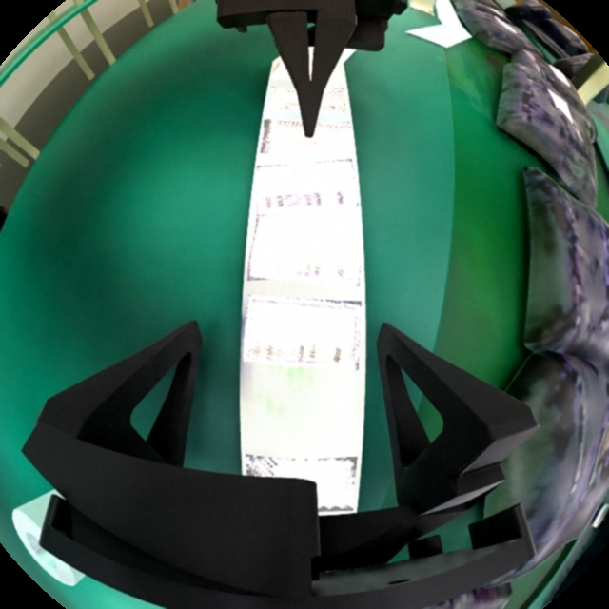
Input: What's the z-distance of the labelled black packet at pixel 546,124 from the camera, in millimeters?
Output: 145
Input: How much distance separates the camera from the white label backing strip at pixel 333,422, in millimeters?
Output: 123
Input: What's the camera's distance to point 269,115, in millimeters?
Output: 152
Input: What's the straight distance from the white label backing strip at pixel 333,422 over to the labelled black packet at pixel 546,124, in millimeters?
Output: 337
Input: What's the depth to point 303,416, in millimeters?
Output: 123
